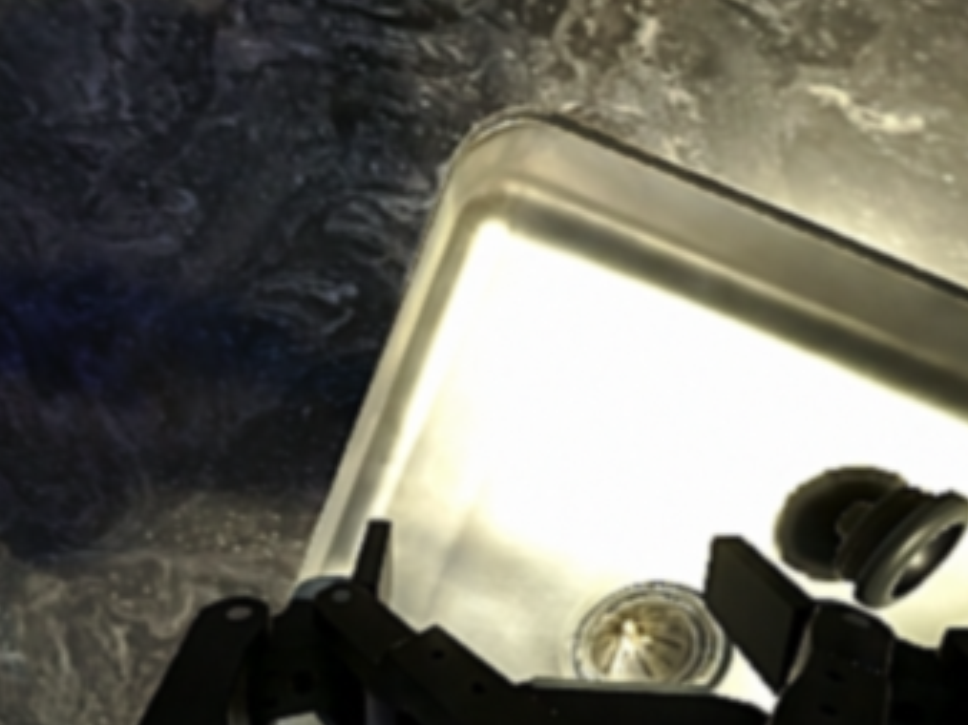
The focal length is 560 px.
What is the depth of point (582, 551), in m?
0.41
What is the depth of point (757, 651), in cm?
12.7
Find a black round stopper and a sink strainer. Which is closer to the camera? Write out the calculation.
Black round stopper: at (900, 540), depth ≈ 32.6 cm
Sink strainer: at (648, 637), depth ≈ 44.3 cm
Compare the depths: 32.6 < 44.3
Closer: black round stopper
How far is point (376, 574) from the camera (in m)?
0.12
